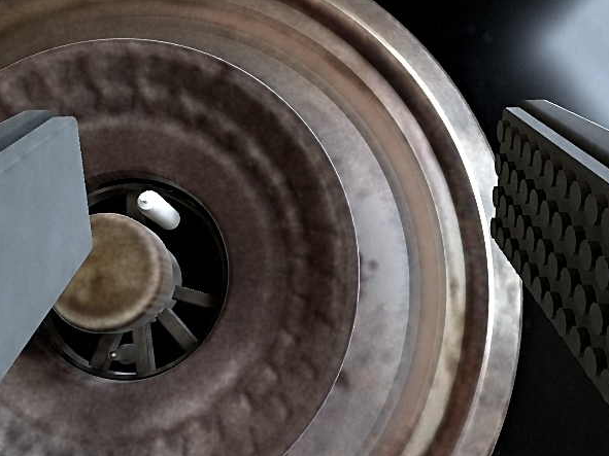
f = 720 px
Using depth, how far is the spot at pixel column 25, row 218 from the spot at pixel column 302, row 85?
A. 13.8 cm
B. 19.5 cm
A. 13.8 cm

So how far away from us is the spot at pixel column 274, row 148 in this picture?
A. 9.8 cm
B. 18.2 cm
B. 18.2 cm

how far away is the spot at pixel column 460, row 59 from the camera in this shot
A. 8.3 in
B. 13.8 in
A. 8.3 in

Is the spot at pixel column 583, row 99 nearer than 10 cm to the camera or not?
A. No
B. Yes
A. No

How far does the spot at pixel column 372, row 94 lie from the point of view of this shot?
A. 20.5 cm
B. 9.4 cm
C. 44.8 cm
A. 20.5 cm

